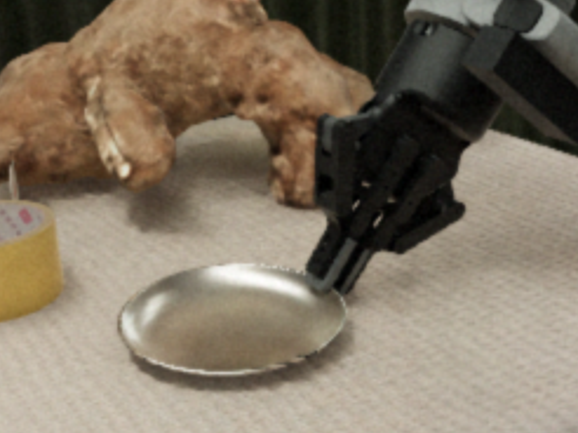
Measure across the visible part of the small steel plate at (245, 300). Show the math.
Real size: about 13.8 cm
Edges: (117, 320), (345, 320)
Size in the image = 345 - 117 = 228 px
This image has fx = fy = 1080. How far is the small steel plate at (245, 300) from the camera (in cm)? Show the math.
Depth = focal length * real size / size in the image = 1080 * 13.8 / 228 = 65.4 cm
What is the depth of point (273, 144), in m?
0.844
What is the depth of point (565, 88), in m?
0.617
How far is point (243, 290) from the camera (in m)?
0.710
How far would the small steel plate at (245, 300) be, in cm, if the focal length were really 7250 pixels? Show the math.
Depth = focal length * real size / size in the image = 7250 * 13.8 / 228 = 438.8 cm
